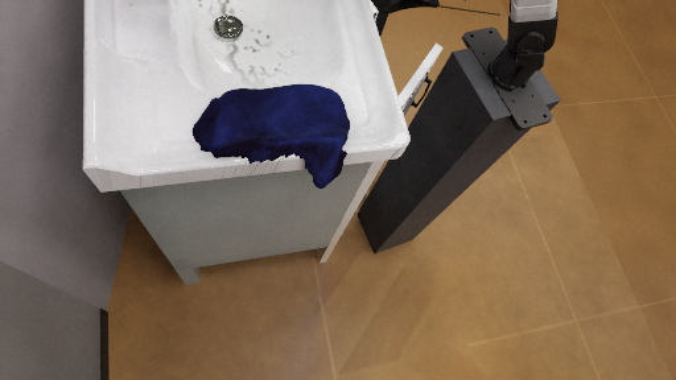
**Question:** Depth to the cabinet door at (x=408, y=93), please. (in inches) Tell me briefly.
**Answer:** Looks like 34.3 in.

**Question:** Report the depth value at point (x=168, y=252). (in inches) Answer in a sentence.
**Answer:** Point (x=168, y=252) sits about 37.3 in away.

**Question:** In terms of distance to the camera, which is greater: point (x=573, y=284) or the dark blue cloth at (x=266, y=131)? Answer in a sentence.
**Answer:** Point (x=573, y=284) sits farther back.

**Question:** How much farther into the scene does point (x=658, y=356) lie than point (x=112, y=246) in inches? Answer in a sentence.
**Answer:** Depth difference is 8.7 in.

